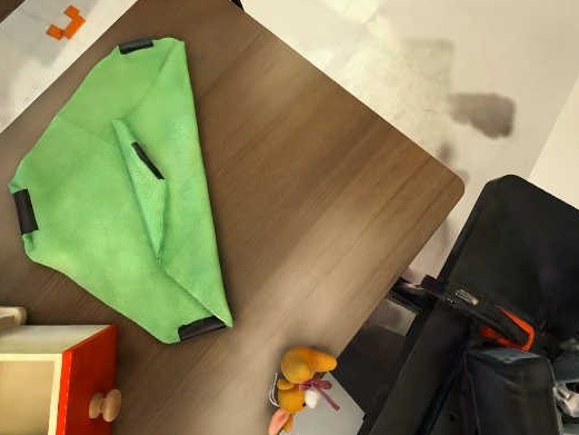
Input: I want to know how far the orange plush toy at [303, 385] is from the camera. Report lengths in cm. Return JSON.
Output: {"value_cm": 24.6}
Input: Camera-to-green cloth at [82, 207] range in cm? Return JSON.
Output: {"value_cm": 25.7}
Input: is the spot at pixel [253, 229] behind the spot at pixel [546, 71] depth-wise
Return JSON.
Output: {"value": false}
